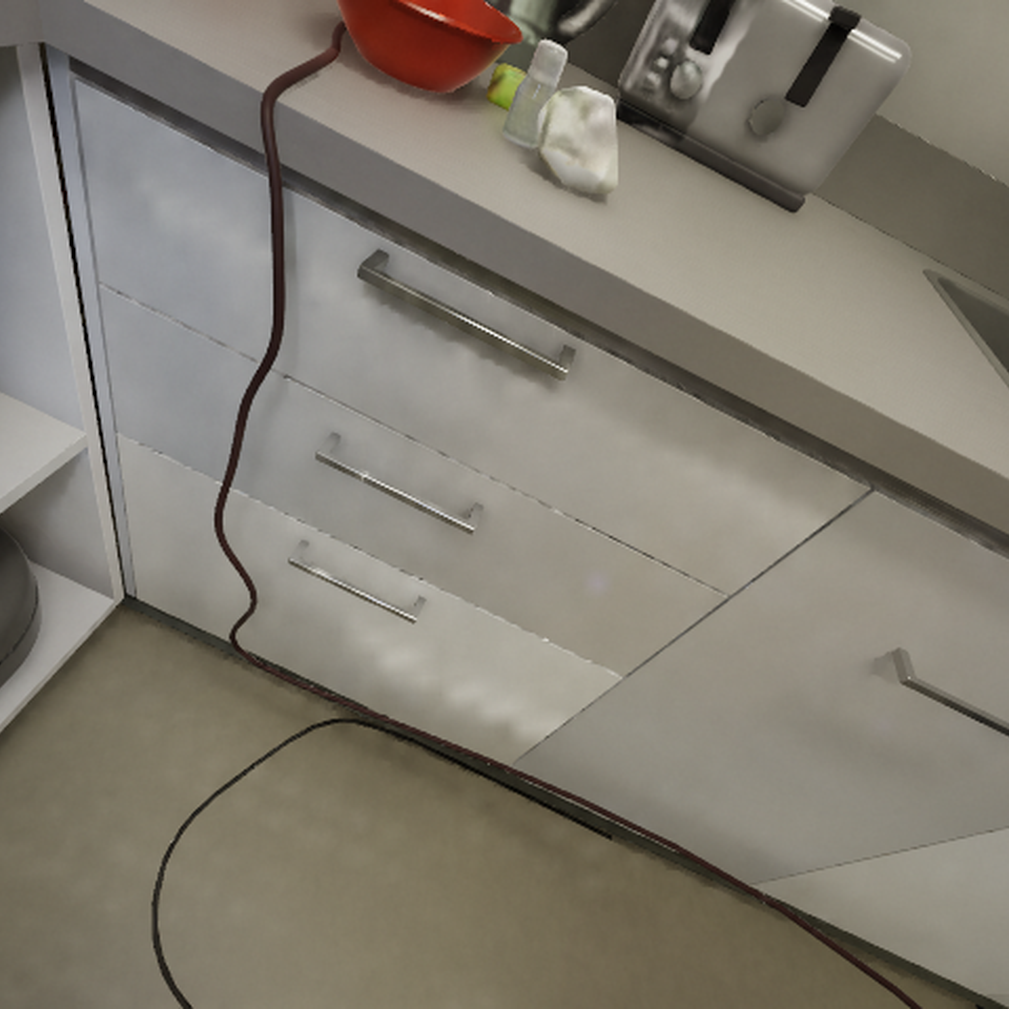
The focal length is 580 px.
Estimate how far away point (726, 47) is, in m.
0.60
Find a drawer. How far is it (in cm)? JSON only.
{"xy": [591, 431], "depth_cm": 48.0}
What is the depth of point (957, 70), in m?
0.71
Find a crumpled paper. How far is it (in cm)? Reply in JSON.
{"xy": [581, 125], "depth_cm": 41.2}
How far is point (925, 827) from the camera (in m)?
0.72
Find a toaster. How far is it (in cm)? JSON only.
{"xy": [738, 110], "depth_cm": 63.2}
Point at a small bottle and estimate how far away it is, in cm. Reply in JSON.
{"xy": [518, 120], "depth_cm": 46.0}
